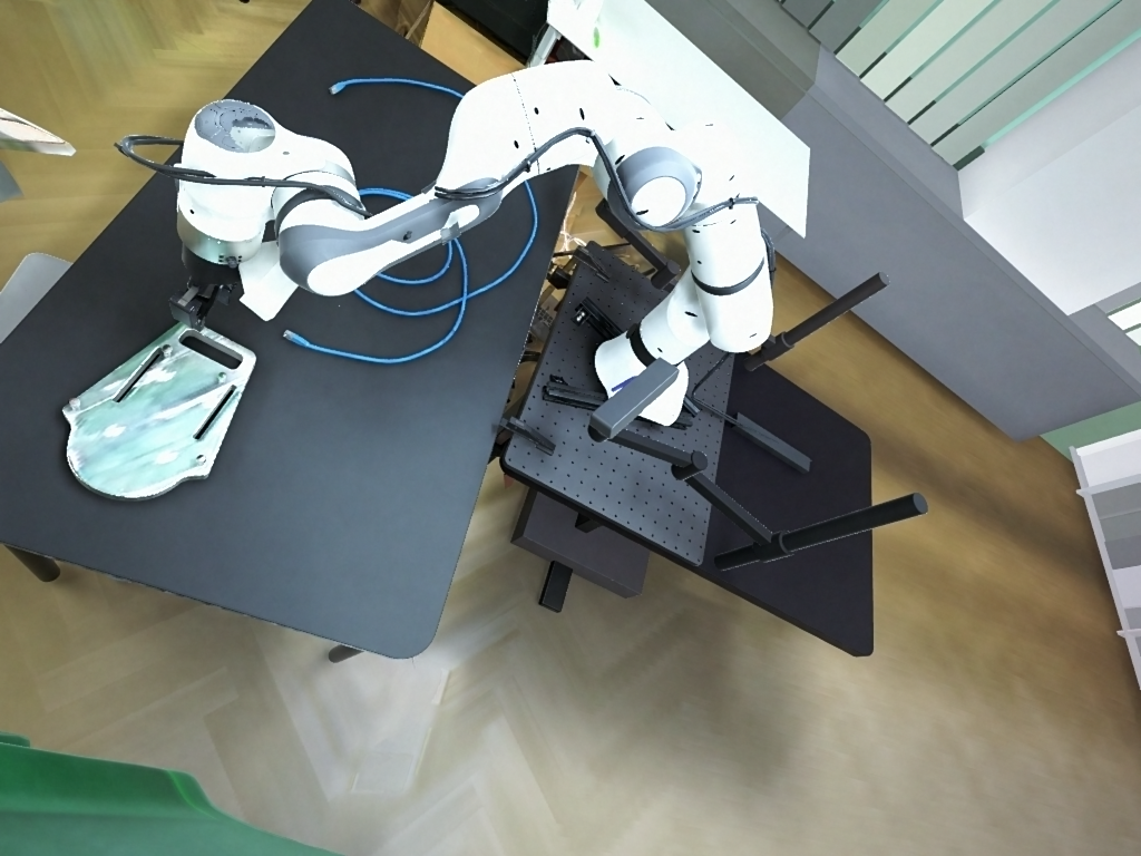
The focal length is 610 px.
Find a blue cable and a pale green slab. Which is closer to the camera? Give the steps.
Blue cable: at (296, 338), depth: about 100.0 cm
Pale green slab: at (163, 402), depth: about 85.9 cm
Comparison: 85.9 < 100.0
Answer: pale green slab
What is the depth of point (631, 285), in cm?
146.7
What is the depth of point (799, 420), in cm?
161.6
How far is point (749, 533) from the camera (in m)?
1.153
